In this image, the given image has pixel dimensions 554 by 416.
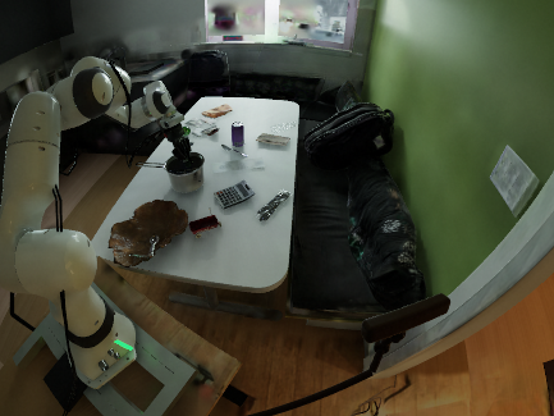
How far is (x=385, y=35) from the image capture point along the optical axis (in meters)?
1.576

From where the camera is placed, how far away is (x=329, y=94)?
7.949 ft

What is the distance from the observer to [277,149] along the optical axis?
4.313 ft

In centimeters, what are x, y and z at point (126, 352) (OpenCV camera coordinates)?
(-37.0, 35.3, 48.9)

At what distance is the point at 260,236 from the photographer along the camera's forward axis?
89.4cm

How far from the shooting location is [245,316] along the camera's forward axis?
1375 mm

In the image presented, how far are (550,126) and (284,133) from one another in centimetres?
127.8

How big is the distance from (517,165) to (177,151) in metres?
1.093

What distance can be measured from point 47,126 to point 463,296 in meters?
1.057

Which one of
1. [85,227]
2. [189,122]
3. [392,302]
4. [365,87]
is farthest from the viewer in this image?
[365,87]

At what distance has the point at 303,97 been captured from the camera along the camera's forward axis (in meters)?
2.330

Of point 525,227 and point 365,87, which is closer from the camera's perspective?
point 525,227

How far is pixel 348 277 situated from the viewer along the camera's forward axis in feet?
3.386

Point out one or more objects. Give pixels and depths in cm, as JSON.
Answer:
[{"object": "steel pot", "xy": [183, 179], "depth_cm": 96.9}, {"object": "black backpack", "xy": [324, 144], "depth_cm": 141.2}, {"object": "brown wooden board", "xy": [132, 238], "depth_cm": 81.9}, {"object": "black floral fabric", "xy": [389, 279], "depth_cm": 87.2}]

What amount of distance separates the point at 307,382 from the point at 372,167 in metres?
1.212

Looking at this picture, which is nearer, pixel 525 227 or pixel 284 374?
pixel 525 227

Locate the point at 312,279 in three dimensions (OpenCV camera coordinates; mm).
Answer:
(146, 291, 1017)

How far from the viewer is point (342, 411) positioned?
101.1cm
